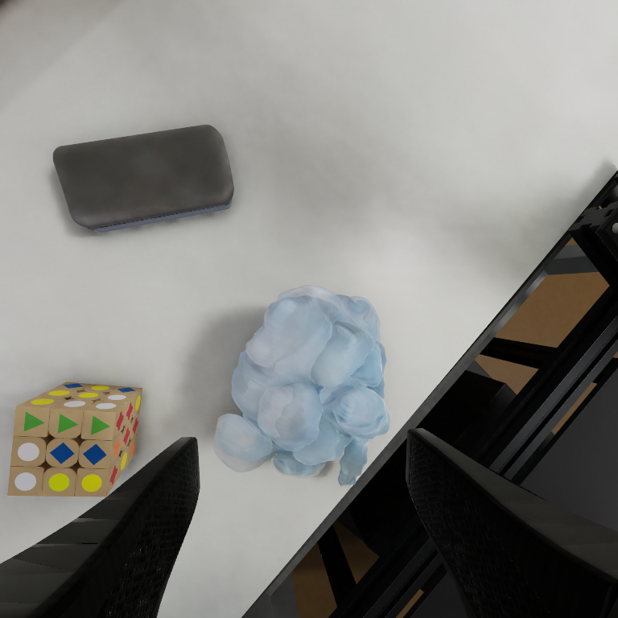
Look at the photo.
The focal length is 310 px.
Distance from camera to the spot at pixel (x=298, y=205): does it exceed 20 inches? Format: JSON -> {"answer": false}
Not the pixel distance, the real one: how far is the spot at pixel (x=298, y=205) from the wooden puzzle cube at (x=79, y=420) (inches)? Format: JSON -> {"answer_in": 8.7}
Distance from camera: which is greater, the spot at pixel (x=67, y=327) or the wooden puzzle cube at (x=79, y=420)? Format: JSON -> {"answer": "spot at pixel (x=67, y=327)"}
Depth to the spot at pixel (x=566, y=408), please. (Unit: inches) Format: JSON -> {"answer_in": 12.9}
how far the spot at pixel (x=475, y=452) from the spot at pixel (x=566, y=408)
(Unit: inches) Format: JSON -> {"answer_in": 3.9}
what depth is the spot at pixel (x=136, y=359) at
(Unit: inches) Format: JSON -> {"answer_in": 9.5}
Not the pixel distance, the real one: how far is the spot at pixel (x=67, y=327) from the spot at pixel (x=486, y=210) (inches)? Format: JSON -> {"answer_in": 14.8}
